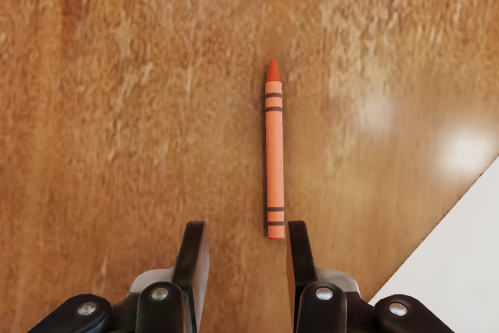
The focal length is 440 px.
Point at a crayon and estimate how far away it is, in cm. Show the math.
Position in the image: (275, 112)
Edge pixels: (272, 58), (276, 239)
Size in pixels = sqrt((276 - 272)^2 + (239 - 58)^2) = 181 px
Physical size: about 8.6 cm
Distance from the camera = focal length * physical size / size in pixels = 440 * 8.6 / 181 = 20.9 cm
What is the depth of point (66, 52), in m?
0.22
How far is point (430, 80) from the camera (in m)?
0.22
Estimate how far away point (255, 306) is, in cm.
21.8
